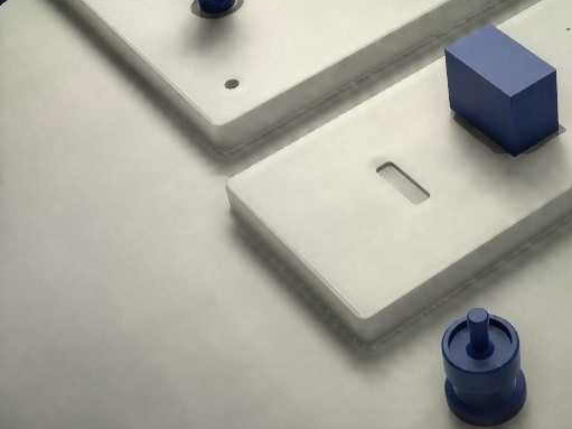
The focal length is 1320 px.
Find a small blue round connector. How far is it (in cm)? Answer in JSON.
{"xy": [470, 358], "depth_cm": 22.8}
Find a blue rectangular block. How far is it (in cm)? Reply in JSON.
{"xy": [522, 104], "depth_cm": 26.2}
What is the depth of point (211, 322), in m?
0.259
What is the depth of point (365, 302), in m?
0.247
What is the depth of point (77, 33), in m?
0.334
